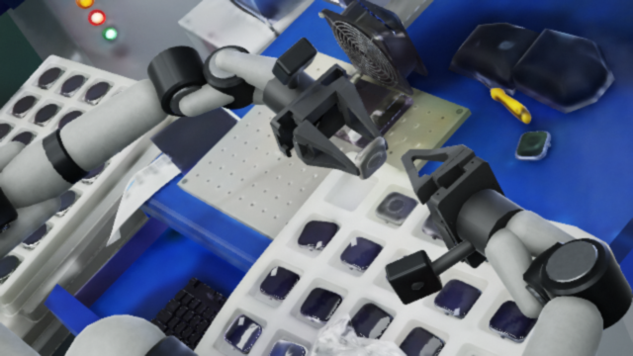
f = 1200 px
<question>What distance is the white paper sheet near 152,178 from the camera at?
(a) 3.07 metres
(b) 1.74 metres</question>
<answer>(b)</answer>
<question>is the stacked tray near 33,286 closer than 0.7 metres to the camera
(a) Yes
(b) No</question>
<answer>(b)</answer>
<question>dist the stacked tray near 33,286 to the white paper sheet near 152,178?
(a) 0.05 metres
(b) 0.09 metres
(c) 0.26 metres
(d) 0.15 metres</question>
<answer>(c)</answer>
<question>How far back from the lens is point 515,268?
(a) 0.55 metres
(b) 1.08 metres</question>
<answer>(b)</answer>
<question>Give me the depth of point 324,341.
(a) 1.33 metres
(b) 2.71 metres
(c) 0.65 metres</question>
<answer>(a)</answer>
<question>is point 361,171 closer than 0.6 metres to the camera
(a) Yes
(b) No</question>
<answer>(b)</answer>
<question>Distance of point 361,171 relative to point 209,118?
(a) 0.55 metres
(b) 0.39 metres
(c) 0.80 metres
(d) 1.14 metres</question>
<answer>(a)</answer>
